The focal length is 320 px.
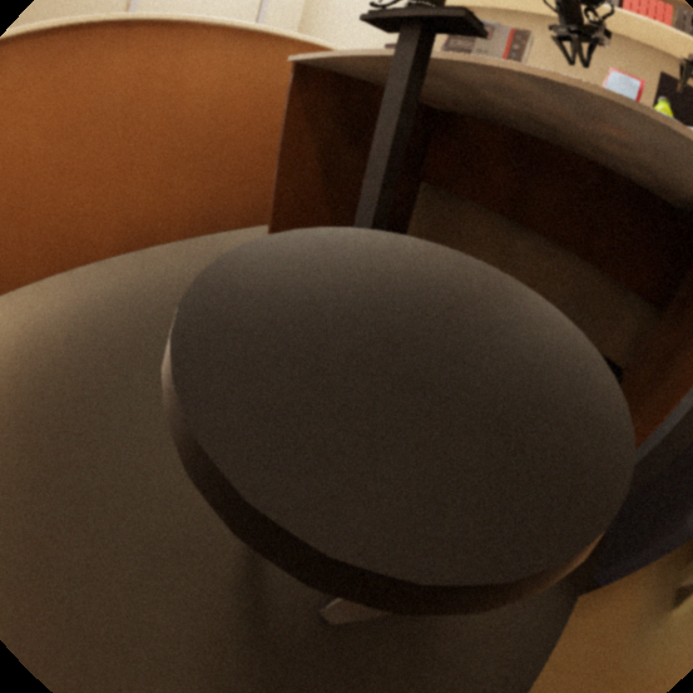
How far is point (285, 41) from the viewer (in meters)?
0.87

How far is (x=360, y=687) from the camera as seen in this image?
269mm

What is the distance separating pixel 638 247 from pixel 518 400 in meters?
1.33

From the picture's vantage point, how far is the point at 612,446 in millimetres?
127

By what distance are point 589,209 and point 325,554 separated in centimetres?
144.6

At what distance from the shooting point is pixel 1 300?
67.6cm

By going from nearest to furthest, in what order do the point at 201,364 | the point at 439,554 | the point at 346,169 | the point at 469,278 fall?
the point at 439,554, the point at 201,364, the point at 469,278, the point at 346,169

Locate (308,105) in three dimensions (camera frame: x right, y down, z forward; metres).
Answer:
(-0.135, -0.806, 0.873)

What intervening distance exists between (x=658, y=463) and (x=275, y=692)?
2.021ft

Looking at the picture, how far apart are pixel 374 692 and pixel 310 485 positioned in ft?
1.55

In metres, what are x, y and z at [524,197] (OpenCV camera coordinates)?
(0.766, -0.644, 1.146)

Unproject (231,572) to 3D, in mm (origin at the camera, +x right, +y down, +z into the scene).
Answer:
(-175, 338, 382)

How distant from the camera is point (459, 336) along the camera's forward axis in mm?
180

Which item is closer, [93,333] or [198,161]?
[93,333]

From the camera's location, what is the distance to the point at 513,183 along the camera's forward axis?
115.8 centimetres

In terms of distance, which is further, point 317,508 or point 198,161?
point 198,161

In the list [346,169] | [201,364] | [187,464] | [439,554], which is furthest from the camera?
[346,169]

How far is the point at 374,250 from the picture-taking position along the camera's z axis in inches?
10.15

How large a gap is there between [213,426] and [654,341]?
1.37 meters

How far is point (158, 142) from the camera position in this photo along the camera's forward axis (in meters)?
0.86

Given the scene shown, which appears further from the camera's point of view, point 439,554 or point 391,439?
point 391,439

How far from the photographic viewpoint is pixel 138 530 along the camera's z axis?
1.268 feet

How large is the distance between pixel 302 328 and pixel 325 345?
1.6 centimetres
